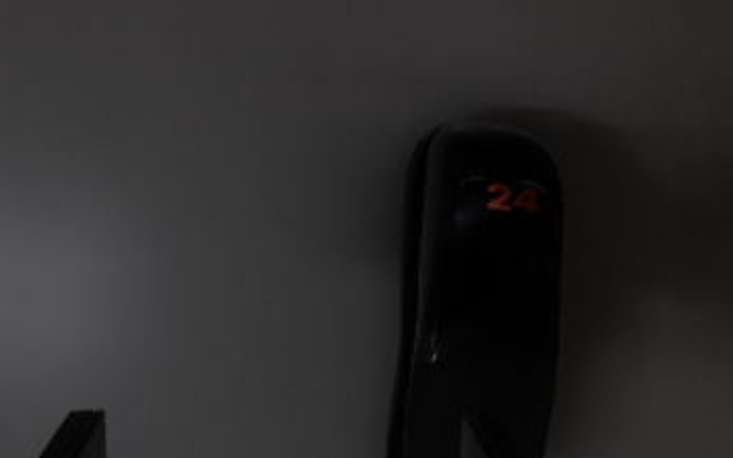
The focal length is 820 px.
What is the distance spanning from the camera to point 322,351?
0.940 feet

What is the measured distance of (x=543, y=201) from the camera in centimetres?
23.5

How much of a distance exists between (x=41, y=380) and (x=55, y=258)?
4.4 cm

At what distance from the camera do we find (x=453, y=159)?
0.240 metres

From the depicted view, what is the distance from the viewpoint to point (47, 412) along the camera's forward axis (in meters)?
0.281

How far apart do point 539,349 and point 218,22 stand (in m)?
0.144

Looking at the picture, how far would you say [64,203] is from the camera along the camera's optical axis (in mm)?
271

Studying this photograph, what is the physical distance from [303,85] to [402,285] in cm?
7.5

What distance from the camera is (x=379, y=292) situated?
28.5 cm

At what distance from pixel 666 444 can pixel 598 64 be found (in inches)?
5.30

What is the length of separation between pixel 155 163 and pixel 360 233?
0.074 meters

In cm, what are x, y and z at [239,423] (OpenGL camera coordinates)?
(-4.5, -6.8, -28.8)

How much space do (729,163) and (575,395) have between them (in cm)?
9.5

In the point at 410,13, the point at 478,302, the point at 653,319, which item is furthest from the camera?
the point at 653,319

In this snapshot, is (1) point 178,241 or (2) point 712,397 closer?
(1) point 178,241

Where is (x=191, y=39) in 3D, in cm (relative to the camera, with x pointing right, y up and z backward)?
(-5.9, 6.4, -26.6)

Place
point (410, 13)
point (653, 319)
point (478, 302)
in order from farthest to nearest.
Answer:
point (653, 319), point (410, 13), point (478, 302)

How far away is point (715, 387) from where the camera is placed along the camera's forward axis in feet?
0.987

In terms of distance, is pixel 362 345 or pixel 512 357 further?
pixel 362 345

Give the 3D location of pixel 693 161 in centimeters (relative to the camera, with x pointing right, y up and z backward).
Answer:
(11.0, 2.3, -28.8)

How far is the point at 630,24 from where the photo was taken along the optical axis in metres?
0.279

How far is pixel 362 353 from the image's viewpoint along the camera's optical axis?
28.8cm

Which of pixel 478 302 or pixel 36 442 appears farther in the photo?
pixel 36 442
